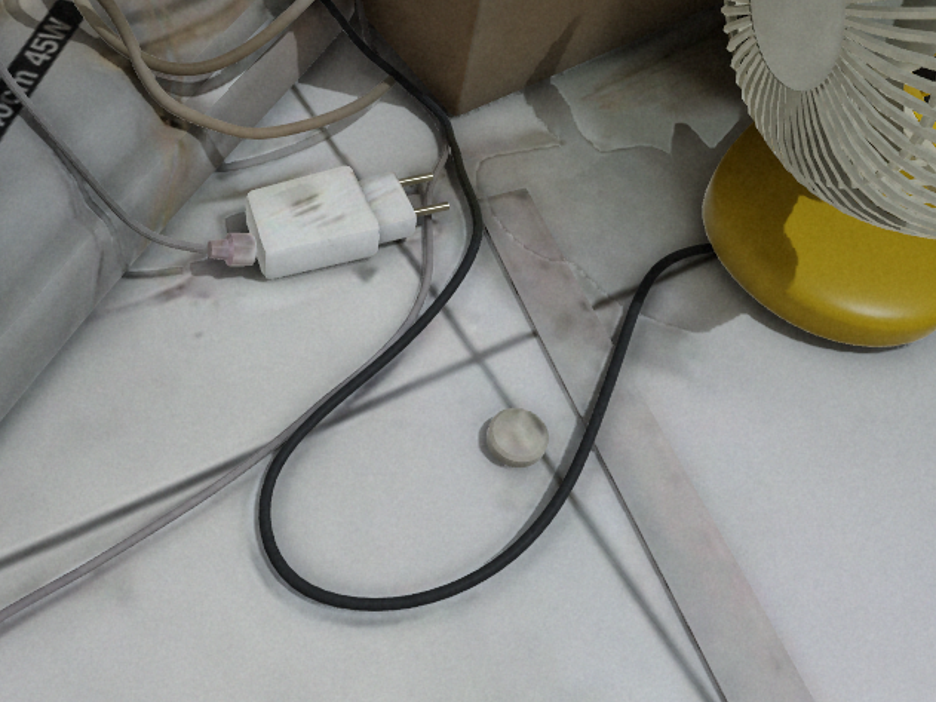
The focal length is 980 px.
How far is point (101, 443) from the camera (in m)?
0.37
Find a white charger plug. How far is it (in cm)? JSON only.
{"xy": [300, 229], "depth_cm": 41.1}
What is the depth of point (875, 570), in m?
0.38
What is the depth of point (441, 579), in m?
0.36
